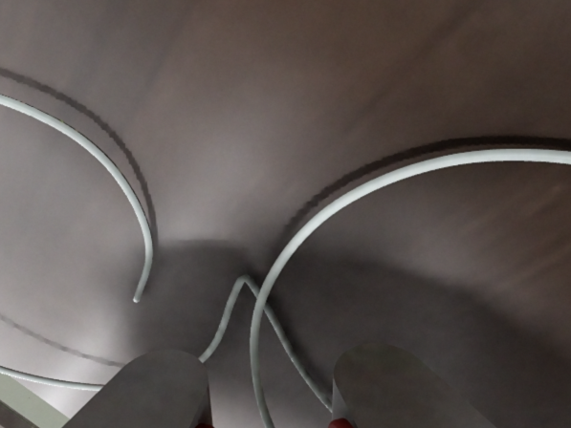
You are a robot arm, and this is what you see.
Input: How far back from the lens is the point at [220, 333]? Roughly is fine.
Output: 18 centimetres
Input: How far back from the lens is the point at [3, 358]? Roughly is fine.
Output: 26 centimetres
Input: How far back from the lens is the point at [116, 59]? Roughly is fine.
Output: 13 centimetres
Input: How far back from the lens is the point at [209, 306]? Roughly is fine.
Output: 18 centimetres
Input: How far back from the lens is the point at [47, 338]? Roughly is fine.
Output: 23 centimetres
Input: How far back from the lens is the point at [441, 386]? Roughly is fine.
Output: 10 centimetres
